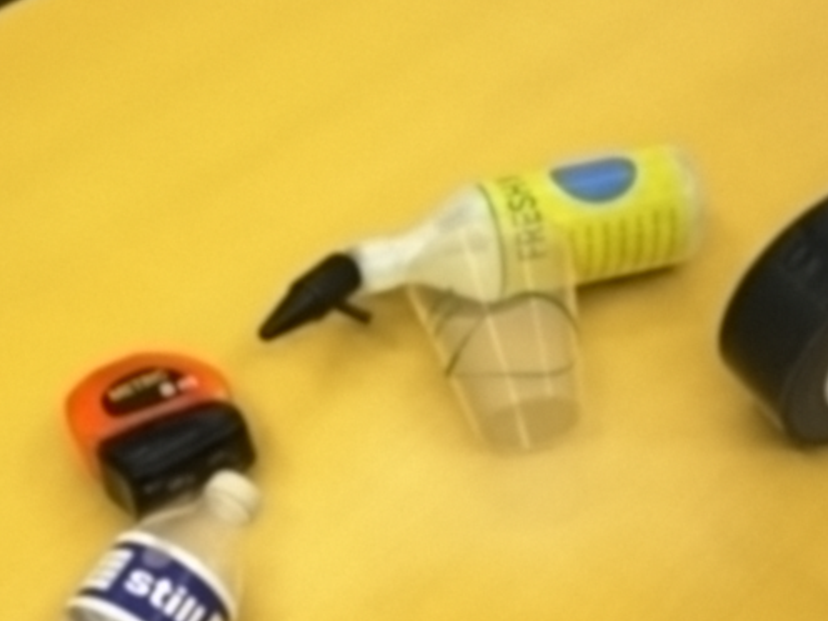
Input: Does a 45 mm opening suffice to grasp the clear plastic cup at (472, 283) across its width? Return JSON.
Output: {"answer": false}
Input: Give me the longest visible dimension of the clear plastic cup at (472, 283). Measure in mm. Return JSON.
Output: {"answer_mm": 117}
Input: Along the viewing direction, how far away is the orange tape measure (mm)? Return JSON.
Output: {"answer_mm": 542}
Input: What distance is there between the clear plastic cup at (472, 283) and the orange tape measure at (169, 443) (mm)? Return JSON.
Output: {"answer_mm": 165}
